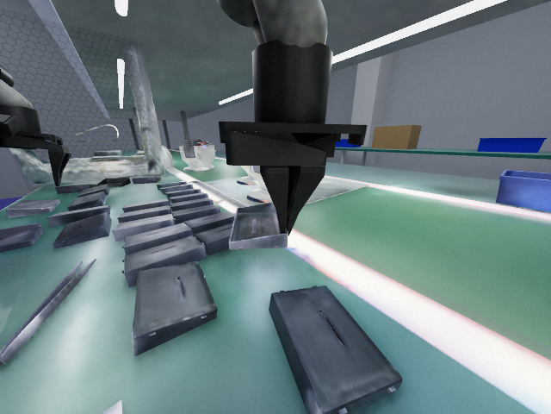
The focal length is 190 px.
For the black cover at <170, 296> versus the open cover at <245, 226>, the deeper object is the open cover.
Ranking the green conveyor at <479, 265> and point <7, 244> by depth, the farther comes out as point <7, 244>.
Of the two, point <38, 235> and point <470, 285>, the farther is point <38, 235>.
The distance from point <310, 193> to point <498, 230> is 14 inches.
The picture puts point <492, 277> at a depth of 8 inches.
